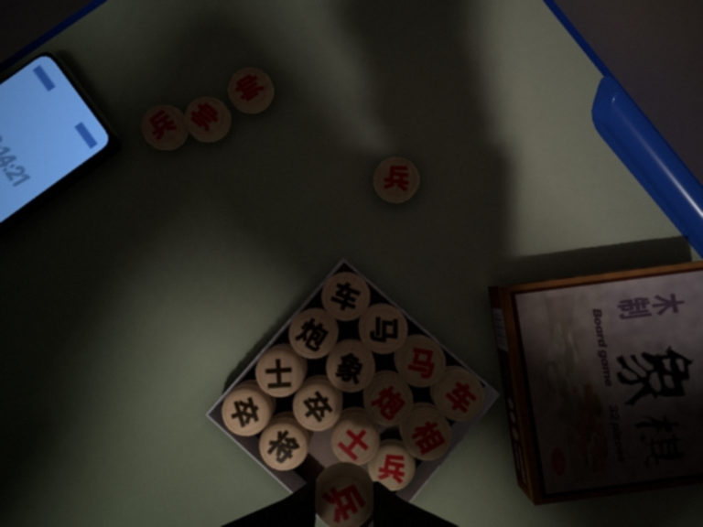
the surface at column 327, row 425 z-depth (m)	0.177
the surface at column 625, row 427 / the surface at column 165, row 119 distance (m)	0.307
the surface at column 165, row 119 camera range (m)	0.197
distance from camera to the surface at column 625, row 427 (m)	0.176
